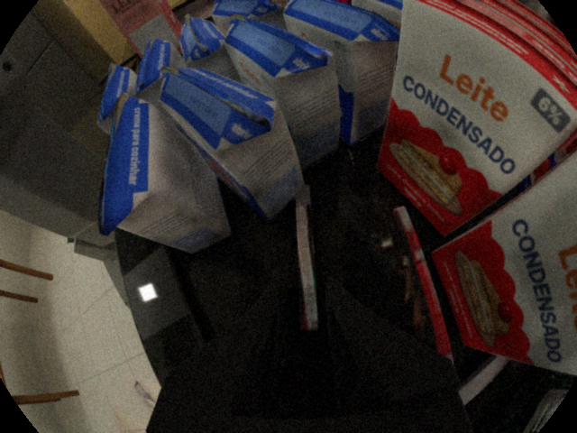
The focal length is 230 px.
Query: What's the z-distance of the point at (266, 34) from the camera? Answer in a sentence.
Result: I'd estimate 8.3 centimeters.
Query: What's the z-distance of the point at (428, 162) from the camera? Answer in a sentence.
Result: I'd estimate 9.1 centimeters.
Query: What's the z-distance of the point at (302, 206) from the camera? Answer in a sentence.
Result: I'd estimate 14.2 centimeters.
Query: What's the z-distance of the point at (292, 329) from the camera? Answer in a sentence.
Result: I'd estimate 12.1 centimeters.
